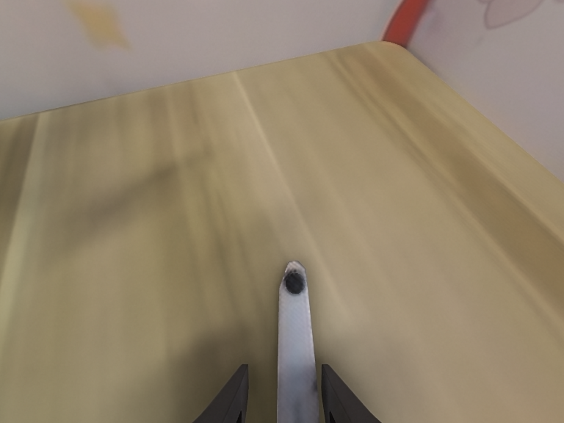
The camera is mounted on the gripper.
I want to know how far pixel <284, 371> is from the camera. 0.084 m
distance from camera to pixel <297, 288>? 0.097 m
camera to pixel <286, 302> distance pls 0.096 m
Give the depth of pixel <305, 316> relative to the camera. 0.093 m
